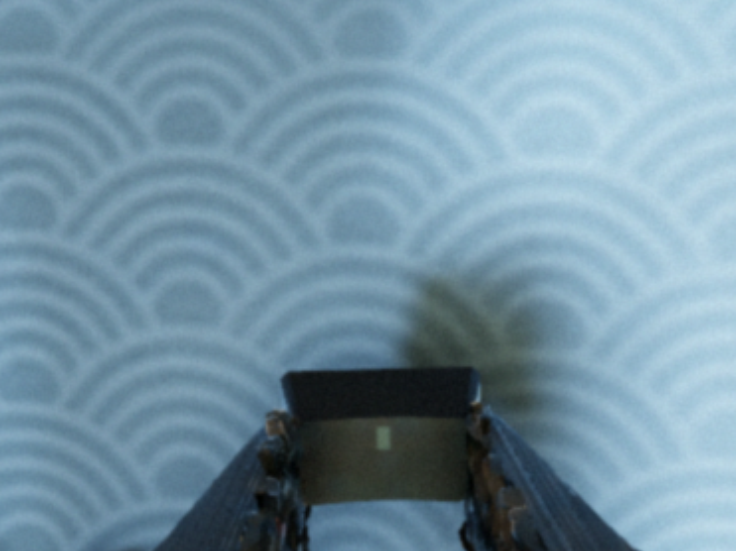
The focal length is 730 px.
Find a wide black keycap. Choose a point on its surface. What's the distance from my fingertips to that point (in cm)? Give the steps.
Where the fingertips would meet: pixel (382, 447), depth ≈ 9.9 cm
Wide black keycap: pixel (350, 437), depth ≈ 9.3 cm
Ahead = object depth − fingertip depth = 9.3 − 9.9 = -0.6 cm
Right of the fingertips ≈ -0.4 cm
Down from the fingertips ≈ -0.3 cm
Distance = √(ahead² + right² + down²) = √((-0.6)² + (-0.4)² + (-0.3)²) = 0.8 cm
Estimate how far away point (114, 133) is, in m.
0.12
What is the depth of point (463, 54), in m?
0.12
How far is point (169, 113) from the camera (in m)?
0.12
